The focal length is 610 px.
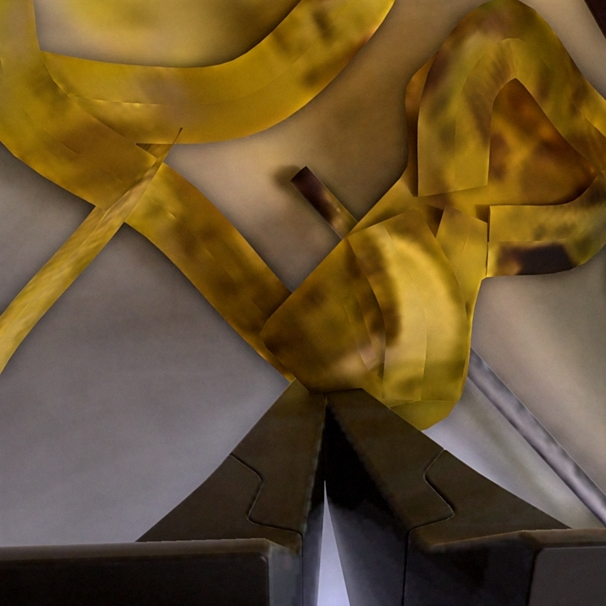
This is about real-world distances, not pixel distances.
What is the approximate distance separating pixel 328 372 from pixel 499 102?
5.8cm

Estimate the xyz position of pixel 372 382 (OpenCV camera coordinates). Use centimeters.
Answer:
(1.1, 1.3, 10.0)

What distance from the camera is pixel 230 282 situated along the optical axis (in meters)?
0.108

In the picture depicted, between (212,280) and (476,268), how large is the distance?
0.046 meters

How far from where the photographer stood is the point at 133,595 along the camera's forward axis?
3.5cm

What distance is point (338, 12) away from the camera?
0.100 metres

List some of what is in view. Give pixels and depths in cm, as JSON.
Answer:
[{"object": "screwdriver", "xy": [533, 434], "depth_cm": 11.6}, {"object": "crumpled yellow strip", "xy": [539, 129], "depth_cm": 11.2}]

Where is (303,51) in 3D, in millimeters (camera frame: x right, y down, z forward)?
(0, -41, 100)

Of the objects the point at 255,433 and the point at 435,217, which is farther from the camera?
the point at 435,217

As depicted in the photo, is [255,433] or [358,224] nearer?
[255,433]

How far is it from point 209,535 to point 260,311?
0.056 m

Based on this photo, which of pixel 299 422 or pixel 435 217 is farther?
pixel 435 217

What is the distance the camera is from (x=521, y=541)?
36mm

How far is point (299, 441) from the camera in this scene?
0.078 metres

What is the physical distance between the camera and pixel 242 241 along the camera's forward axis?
0.346ft

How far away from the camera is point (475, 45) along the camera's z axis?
94 millimetres

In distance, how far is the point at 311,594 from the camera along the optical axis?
0.239 ft

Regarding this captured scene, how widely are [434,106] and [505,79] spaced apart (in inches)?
0.52
